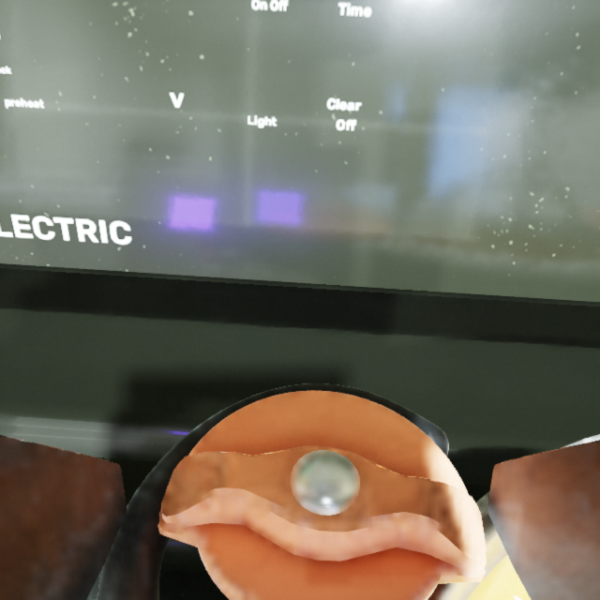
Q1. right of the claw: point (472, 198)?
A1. Yep

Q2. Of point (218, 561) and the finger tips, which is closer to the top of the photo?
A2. The finger tips are nearer the top of the photo than point (218, 561).

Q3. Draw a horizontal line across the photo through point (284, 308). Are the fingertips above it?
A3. Nope.

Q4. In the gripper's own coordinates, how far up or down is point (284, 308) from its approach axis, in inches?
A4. Shift 0.4 in down.

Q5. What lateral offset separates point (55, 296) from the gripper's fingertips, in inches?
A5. Just about 4.3 in left.

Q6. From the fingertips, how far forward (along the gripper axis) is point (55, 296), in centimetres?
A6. Around 13.2 cm forward.

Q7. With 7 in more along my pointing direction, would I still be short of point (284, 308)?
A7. Nope

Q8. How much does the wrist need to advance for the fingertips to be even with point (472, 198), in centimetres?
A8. 7.3 cm more.

